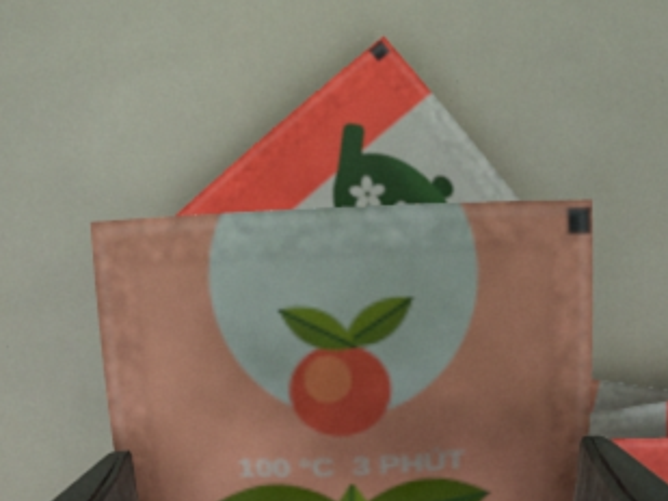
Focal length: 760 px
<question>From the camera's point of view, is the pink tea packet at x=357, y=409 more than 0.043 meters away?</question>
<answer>Yep</answer>
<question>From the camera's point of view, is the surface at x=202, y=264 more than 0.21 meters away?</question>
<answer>Nope</answer>
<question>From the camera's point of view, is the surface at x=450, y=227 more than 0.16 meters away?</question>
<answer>Nope</answer>
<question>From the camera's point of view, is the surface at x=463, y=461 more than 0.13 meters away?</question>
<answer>Nope</answer>
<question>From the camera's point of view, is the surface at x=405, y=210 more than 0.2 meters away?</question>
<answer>Nope</answer>
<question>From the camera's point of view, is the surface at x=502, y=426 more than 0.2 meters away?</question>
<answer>Nope</answer>
